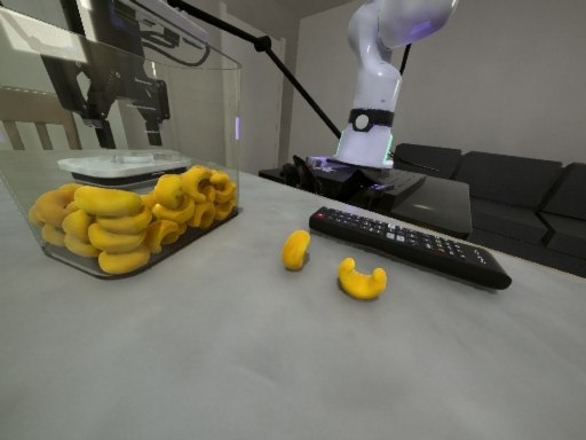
> From the camera's point of view, which is nearer: the puff seen at (362, 290) or point (252, 364)?
The nearer one is point (252, 364).
> Could you figure out which of the black remote control seen at (472, 264) and point (341, 308) is farther away?
Farther: the black remote control seen at (472, 264)
> Could you check which is nearer to the camera, point (395, 230) or point (182, 411)?
Point (182, 411), by the look of it.
> How far do you reckon the black remote control seen at (472, 264) is from the puff seen at (362, 290)?
About 9.6 cm.
> Checking: how far is point (104, 419) from my camera right now?
Looks like 7.1 cm.
> I want to know how far point (420, 248) is from the camera.
Its depth is about 16.6 cm.
> Depth reading at point (504, 320)?
The depth is 13.2 cm.
> Measure how far point (182, 411) and point (395, 230) are from each other.
Somewhere around 19.7 cm.
